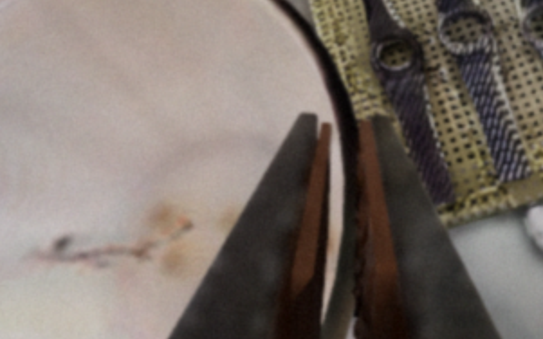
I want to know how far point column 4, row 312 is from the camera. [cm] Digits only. 15.8
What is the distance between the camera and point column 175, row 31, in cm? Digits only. 13.9
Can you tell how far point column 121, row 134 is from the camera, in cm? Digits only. 17.5
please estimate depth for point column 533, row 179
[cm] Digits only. 20.6
